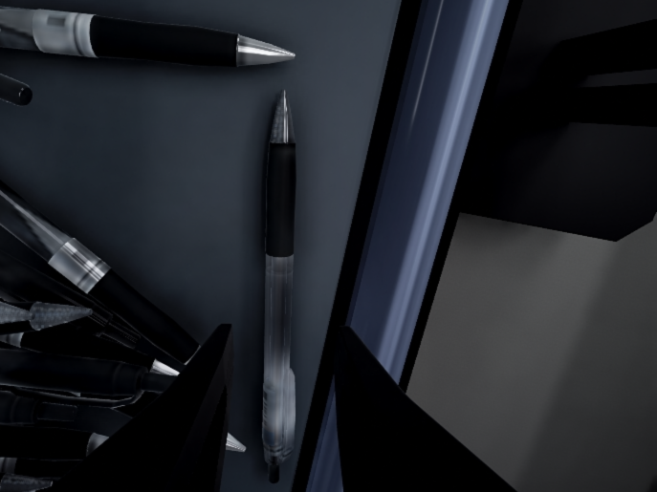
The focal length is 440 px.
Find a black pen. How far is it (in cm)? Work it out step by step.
Pixel: (74, 380)
Endpoints: (45, 401), (50, 353)
Apparent span = sqrt((50 - 45)^2 + (401 - 353)^2) = 48 px
Real span ≈ 1.3 cm
Distance from the camera = focal length * real span / apparent span = 440 * 1.3 / 48 = 11.9 cm
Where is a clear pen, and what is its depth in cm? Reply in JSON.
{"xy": [280, 377], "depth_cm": 15.1}
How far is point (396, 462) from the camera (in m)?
0.061
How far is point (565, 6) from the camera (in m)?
0.861
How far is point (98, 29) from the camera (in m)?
0.117
